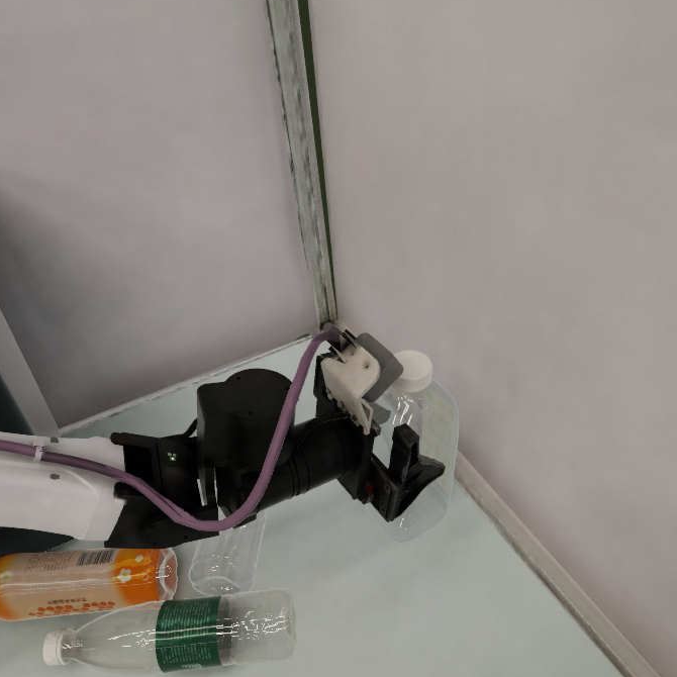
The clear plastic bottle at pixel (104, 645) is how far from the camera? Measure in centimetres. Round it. 52
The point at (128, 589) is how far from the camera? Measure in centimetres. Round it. 56
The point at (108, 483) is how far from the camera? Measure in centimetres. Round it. 41
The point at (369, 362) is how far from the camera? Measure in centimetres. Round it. 46
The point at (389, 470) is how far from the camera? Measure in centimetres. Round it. 51
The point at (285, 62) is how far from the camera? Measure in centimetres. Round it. 71
